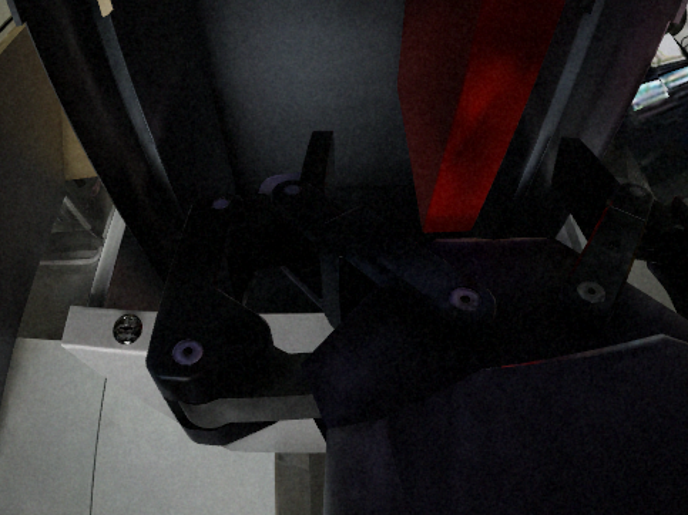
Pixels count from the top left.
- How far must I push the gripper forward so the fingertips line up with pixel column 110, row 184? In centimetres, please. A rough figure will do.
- 6 cm
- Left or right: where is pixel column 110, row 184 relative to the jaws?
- Left
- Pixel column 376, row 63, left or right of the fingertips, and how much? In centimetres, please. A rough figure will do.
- Left by 2 cm
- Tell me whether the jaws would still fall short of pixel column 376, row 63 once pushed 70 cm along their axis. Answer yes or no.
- No
